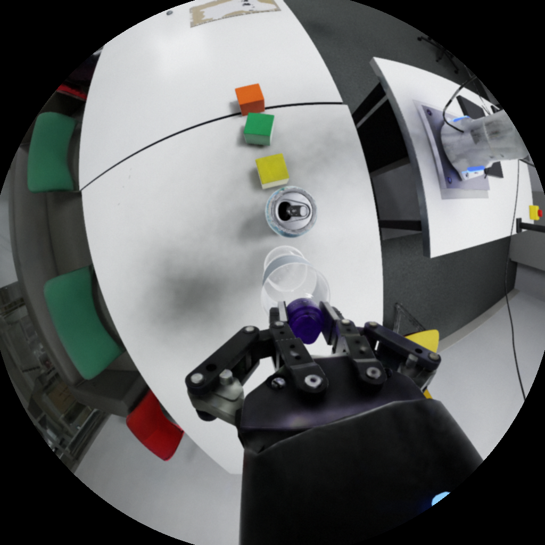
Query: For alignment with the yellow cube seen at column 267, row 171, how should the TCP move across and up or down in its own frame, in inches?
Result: left by 1.2 inches; up by 6.5 inches
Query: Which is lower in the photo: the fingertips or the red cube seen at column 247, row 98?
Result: the fingertips
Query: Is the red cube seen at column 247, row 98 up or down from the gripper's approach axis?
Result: up
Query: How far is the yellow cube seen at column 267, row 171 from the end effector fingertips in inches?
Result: 10.1 inches
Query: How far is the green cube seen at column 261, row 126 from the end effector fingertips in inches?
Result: 12.9 inches
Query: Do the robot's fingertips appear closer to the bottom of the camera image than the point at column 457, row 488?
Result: no
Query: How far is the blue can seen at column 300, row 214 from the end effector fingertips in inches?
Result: 4.4 inches
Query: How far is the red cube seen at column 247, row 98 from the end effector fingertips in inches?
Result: 15.3 inches
